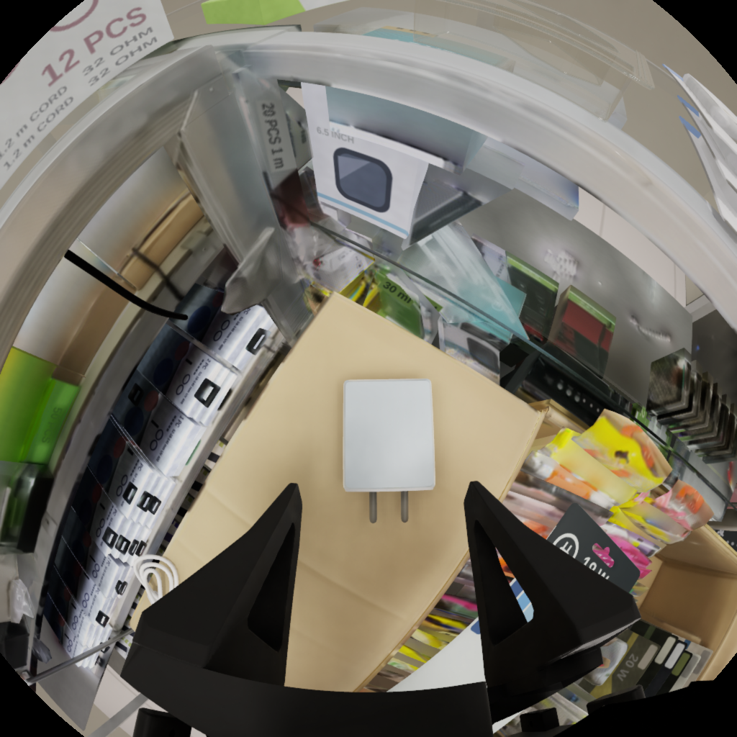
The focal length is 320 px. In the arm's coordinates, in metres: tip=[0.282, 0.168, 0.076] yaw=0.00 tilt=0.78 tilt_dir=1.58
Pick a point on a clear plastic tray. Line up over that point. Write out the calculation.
Clear plastic tray: pixel (484, 24)
Spot straight below the gripper: (381, 486)
Gap right in the image ≈ 0.042 m
Gap up in the image ≈ 0.165 m
Image right, in the arm's axes = (cos(yaw), sin(yaw)) = (cos(0.00), sin(0.00)) = (1.000, 0.000)
Image up, in the arm's axes = (-sin(yaw), cos(yaw)) = (0.000, 1.000)
Move = gap right * image right + gap up * image up = 0.042 * (1.000, 0.000) + 0.165 * (0.000, 1.000) = (0.042, 0.165) m
Target = tip + move = (0.282, 0.168) + (0.042, 0.165) = (0.324, 0.333) m
Length of the move = sqrt(0.042^2 + 0.165^2) = 0.170 m
Lined up already (within 0.02 m)? 0.170 >= 0.02, so no
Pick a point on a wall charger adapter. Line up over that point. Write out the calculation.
Wall charger adapter: pixel (399, 423)
Spot straight below the gripper: (381, 486)
Gap right in the image ≈ 0.010 m
Gap up in the image ≈ 0.031 m
Image right, in the arm's axes = (cos(yaw), sin(yaw)) = (cos(0.00), sin(0.00)) = (1.000, 0.000)
Image up, in the arm's axes = (-sin(yaw), cos(yaw)) = (0.000, 1.000)
Move = gap right * image right + gap up * image up = 0.010 * (1.000, 0.000) + 0.031 * (0.000, 1.000) = (0.010, 0.031) m
Target = tip + move = (0.282, 0.168) + (0.010, 0.031) = (0.292, 0.199) m
Length of the move = sqrt(0.010^2 + 0.031^2) = 0.033 m
Lined up already (within 0.02 m)? 0.033 >= 0.02, so no
